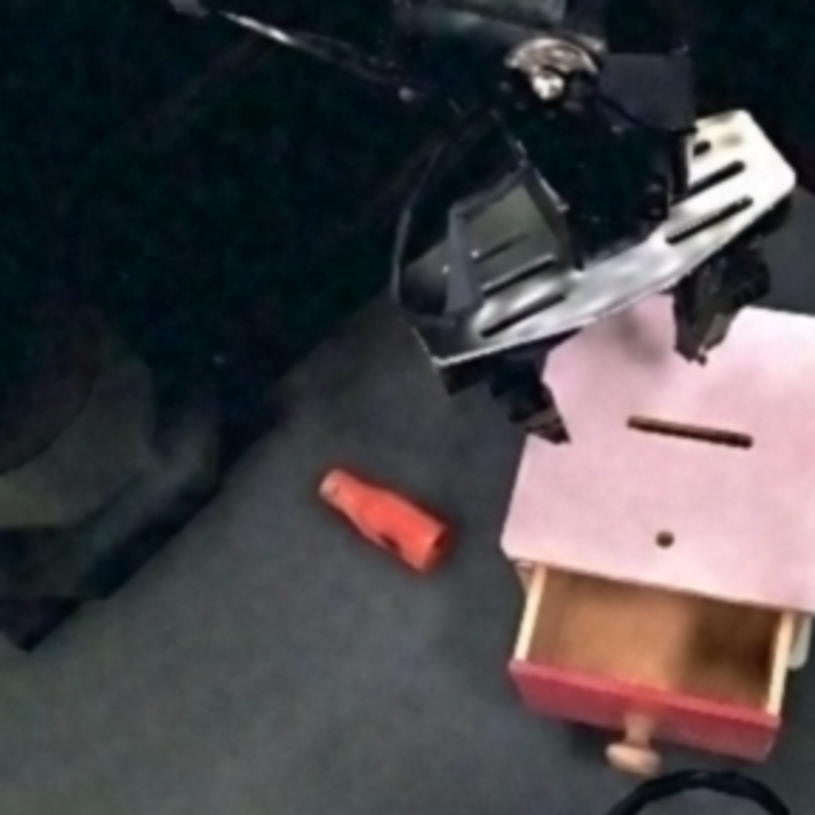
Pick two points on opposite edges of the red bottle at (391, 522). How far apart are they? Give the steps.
Actual size: about 7.8 cm
Edges: (324, 481), (444, 554)
Size in pixels = sqrt((444 - 324)^2 + (554 - 481)^2) = 140 px
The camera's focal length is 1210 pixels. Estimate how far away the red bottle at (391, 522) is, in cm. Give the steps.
Distance = focal length * actual size / size in pixels = 1210 * 7.8 / 140 = 67.4 cm
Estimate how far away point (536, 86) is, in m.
0.329
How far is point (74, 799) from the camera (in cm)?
63.6
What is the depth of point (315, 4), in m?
0.329
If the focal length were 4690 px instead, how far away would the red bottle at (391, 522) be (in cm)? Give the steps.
Distance = focal length * actual size / size in pixels = 4690 * 7.8 / 140 = 261.3 cm
